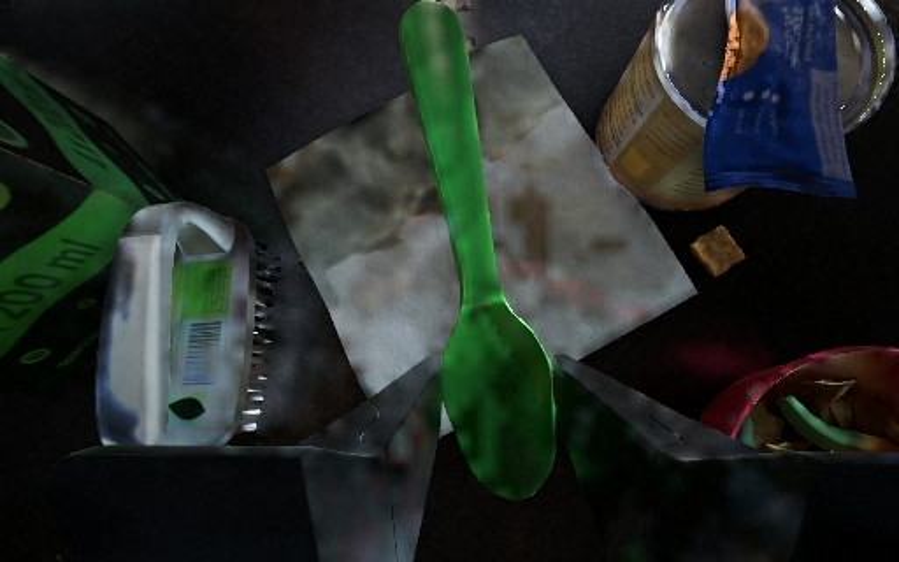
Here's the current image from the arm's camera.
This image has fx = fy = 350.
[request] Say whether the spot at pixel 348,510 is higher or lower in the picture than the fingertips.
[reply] Lower.
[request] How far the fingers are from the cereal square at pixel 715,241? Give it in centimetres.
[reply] 14.8 cm.
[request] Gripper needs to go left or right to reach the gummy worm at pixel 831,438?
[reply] Right.
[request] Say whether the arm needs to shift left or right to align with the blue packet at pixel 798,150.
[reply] Right.
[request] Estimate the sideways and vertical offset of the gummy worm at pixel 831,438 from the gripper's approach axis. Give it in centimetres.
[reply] Right 13.7 cm, then down 4.2 cm.
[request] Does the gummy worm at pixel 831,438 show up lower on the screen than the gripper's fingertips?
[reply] Yes.
